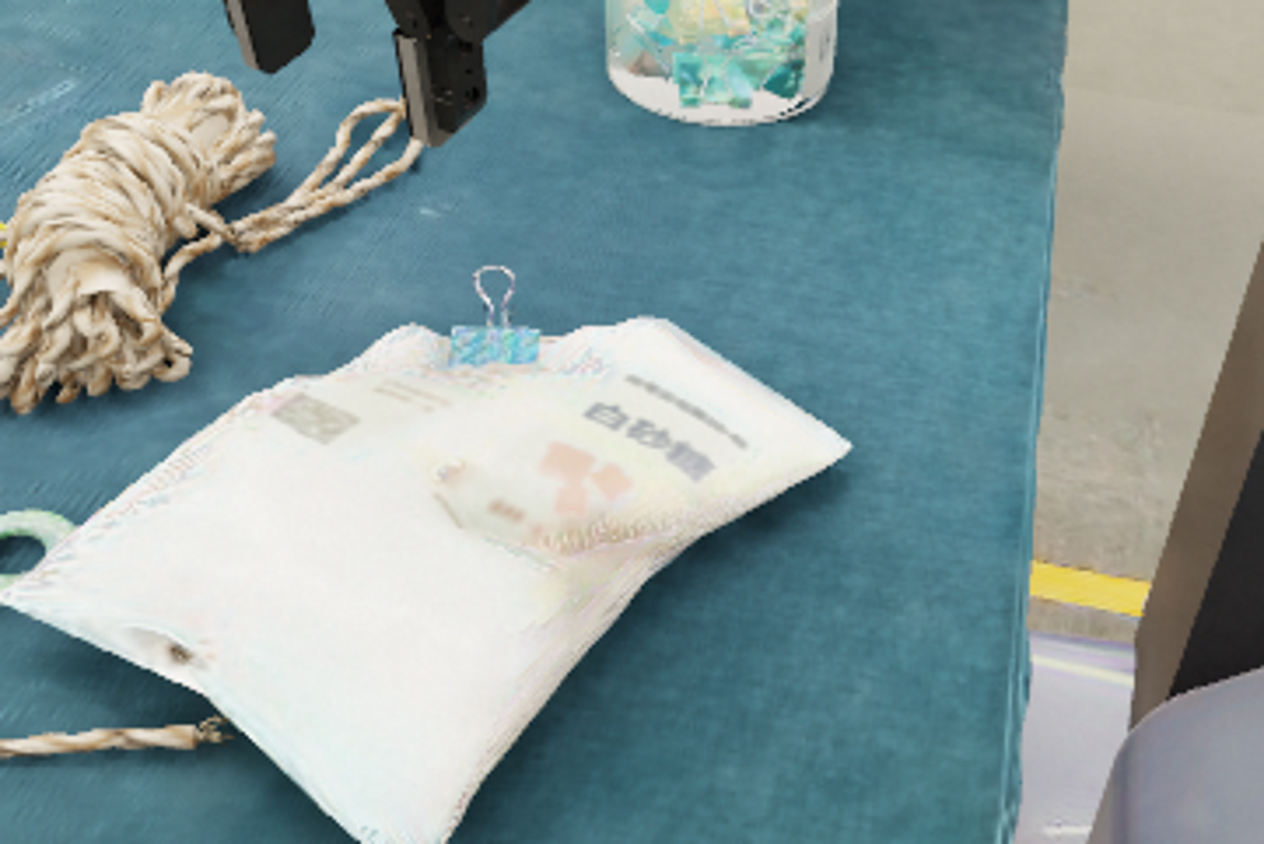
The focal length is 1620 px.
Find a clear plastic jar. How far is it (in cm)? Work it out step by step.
Pixel: (744, 47)
Edge pixels: (606, 28), (832, 51)
Apparent size = √((832 − 606)² + (51 − 28)²) = 227 px
Actual size ≈ 9.2 cm
Distance = focal length × actual size / apparent size = 1620 × 9.2 / 227 = 65.7 cm
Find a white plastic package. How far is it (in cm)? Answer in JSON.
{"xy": [383, 611], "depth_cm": 39.6}
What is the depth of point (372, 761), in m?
0.379
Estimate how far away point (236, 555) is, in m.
0.409
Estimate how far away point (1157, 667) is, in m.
0.885
